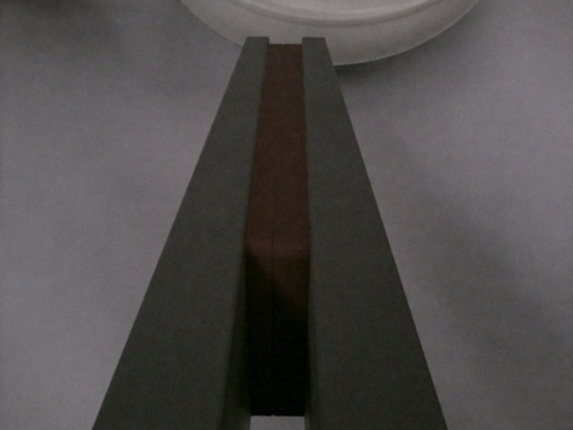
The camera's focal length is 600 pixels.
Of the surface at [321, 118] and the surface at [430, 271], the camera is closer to the surface at [321, 118].
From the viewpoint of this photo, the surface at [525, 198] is 0.208 m away.
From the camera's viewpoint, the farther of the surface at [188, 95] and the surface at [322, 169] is the surface at [188, 95].
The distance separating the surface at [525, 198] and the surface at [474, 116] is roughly 0.034 m.
